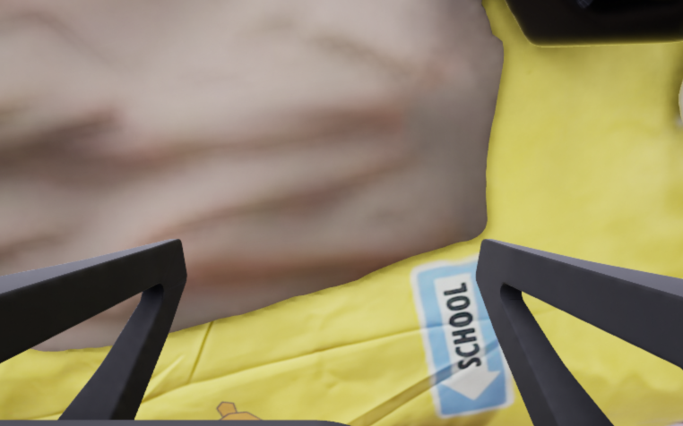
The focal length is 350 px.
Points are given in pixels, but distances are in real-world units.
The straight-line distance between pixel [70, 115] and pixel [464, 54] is 0.26 m.
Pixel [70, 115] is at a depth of 0.22 m.
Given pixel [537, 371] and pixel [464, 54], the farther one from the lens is pixel [464, 54].
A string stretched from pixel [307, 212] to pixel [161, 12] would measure 0.16 m.
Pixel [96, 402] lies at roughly 0.08 m from the camera.
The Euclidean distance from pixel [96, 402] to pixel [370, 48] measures 0.21 m.
